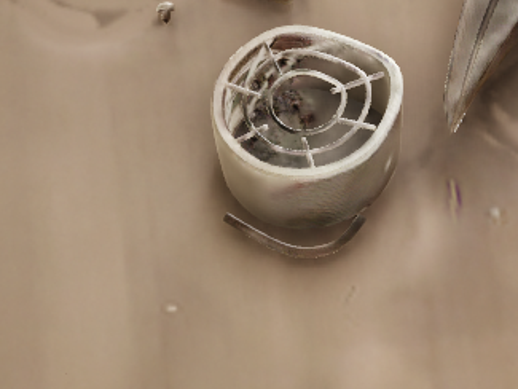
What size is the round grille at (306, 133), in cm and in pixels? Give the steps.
Actual span ≈ 5.4 cm
Opposite edges: (306, 25), (306, 258)
Span in the image = 258 - 25 = 233 px
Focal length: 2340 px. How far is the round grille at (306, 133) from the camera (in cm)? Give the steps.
Distance from the camera = focal length · actual span / span in the image = 2340 · 5.4 / 233 = 54.2 cm
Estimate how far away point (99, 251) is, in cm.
51.9
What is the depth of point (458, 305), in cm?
50.9
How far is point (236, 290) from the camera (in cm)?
51.2
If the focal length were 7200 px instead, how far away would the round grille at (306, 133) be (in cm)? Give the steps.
Distance from the camera = focal length · actual span / span in the image = 7200 · 5.4 / 233 = 166.9 cm
